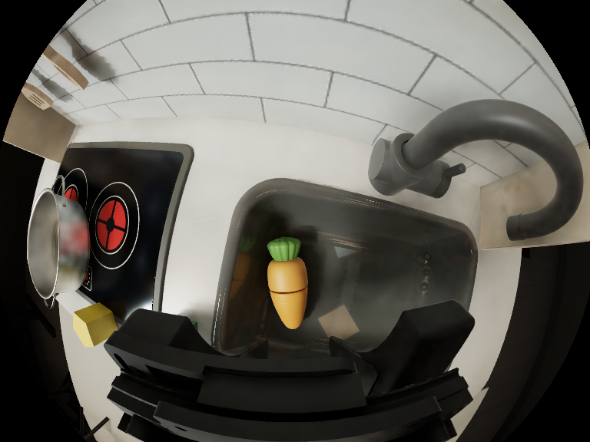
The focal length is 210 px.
| distance camera to the pot at pixel x=61, y=232 | 107 mm. |
| viewer distance to the yellow block at pixel x=90, y=324 | 109 mm. |
| farther item, the carrot at pixel x=290, y=303 vs the tap lever at pixel x=439, y=191 | The carrot. |
| the tap spout at pixel x=488, y=112 z distance from camera | 54 mm. |
| point x=430, y=351 compared to point x=87, y=210, nearer | Point x=430, y=351. |
